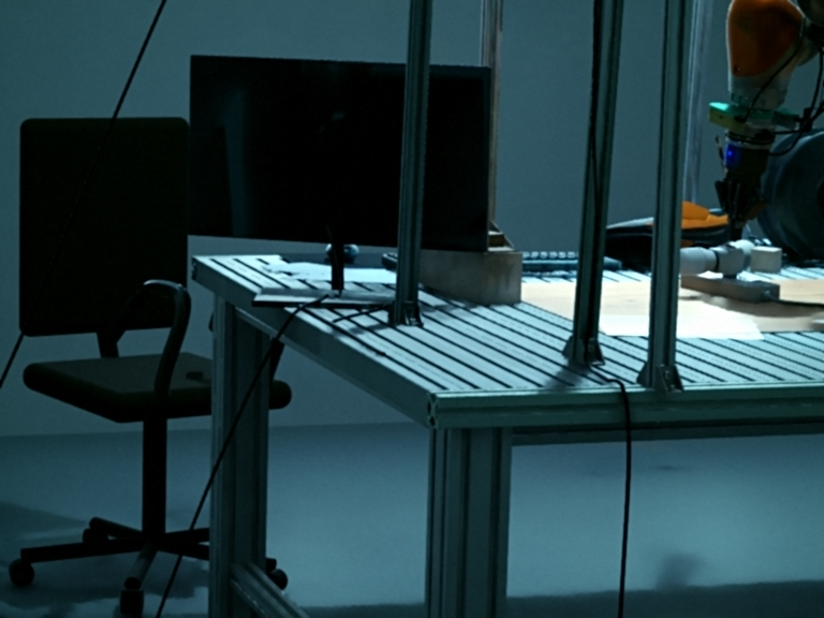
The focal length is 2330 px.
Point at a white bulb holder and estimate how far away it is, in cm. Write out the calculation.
Location: (733, 262)
Endpoints: (726, 245), (726, 277)
Size in pixels = 277 - 245 = 32 px
Physical size: about 5.9 cm
Distance from the camera = focal length * physical size / size in pixels = 2330 * 5.9 / 32 = 429.6 cm
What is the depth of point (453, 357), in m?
3.38
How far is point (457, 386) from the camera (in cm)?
313.2
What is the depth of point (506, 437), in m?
3.17
